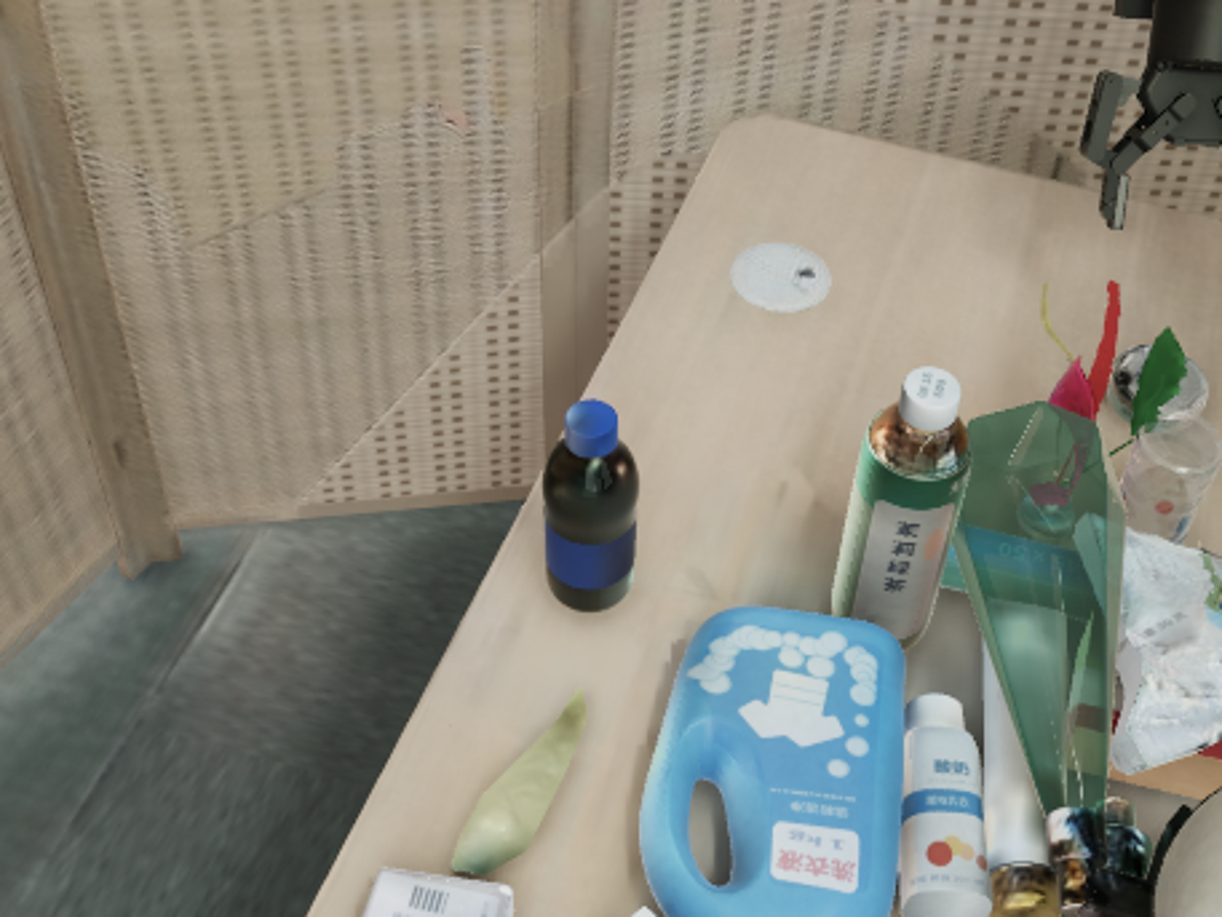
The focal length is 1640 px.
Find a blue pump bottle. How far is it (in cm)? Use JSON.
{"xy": [808, 728], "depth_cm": 89.8}
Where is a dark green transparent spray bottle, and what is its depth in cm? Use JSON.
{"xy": [1052, 498], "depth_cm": 91.4}
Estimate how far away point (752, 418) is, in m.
1.132
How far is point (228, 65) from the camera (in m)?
1.405
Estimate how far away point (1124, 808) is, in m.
0.914
